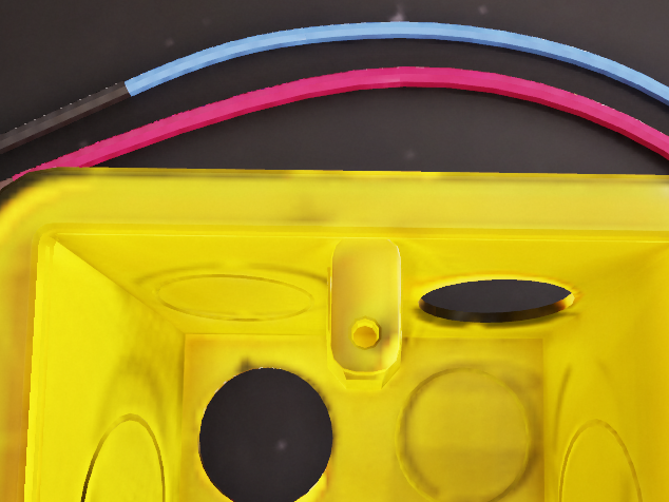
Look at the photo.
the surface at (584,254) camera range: 3.9 inches.
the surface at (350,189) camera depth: 3.7 inches.
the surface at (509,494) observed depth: 5.1 inches.
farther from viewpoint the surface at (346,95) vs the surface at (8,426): The surface at (346,95).
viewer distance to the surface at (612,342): 4.3 inches.
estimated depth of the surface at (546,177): 3.7 inches.
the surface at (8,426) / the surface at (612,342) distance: 2.6 inches.
